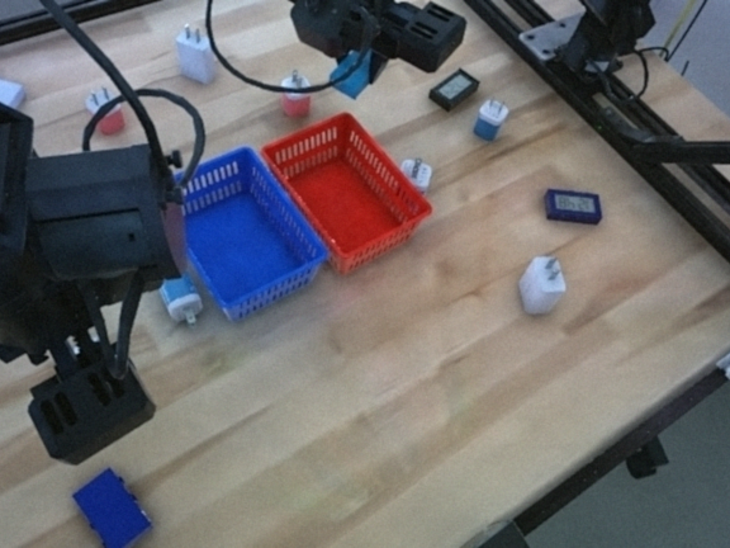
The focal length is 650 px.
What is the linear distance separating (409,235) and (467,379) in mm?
158

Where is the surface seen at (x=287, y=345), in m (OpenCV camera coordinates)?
(-0.072, 0.066, 0.600)

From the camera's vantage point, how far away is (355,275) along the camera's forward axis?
0.65 metres

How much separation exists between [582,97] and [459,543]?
54.1 centimetres

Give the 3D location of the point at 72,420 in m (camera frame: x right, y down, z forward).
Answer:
(-0.165, 0.083, 0.367)

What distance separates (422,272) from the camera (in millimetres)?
657

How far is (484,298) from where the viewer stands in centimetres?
64.8

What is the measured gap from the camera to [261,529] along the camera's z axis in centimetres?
51.7

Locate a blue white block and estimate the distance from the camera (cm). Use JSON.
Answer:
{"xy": [180, 305], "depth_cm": 57.8}

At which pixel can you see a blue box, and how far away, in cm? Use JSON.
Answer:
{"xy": [128, 521], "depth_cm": 49.5}

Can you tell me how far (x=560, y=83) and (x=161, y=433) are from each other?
611mm

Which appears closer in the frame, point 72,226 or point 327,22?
point 72,226

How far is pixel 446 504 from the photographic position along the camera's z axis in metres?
0.54

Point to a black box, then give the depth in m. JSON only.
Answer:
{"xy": [454, 85], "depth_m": 0.783}

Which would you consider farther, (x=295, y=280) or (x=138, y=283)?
(x=295, y=280)

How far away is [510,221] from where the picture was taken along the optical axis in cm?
70.2

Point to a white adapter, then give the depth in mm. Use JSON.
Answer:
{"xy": [540, 300], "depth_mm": 619}

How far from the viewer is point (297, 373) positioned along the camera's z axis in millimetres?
587

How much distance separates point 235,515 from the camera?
0.52 metres

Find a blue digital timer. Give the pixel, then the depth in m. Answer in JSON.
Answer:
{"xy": [567, 203], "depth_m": 0.705}

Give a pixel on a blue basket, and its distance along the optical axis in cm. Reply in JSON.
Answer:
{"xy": [223, 258], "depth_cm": 63.8}

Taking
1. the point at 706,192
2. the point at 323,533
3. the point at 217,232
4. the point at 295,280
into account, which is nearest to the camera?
the point at 323,533

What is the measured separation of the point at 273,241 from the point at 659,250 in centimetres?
41.7
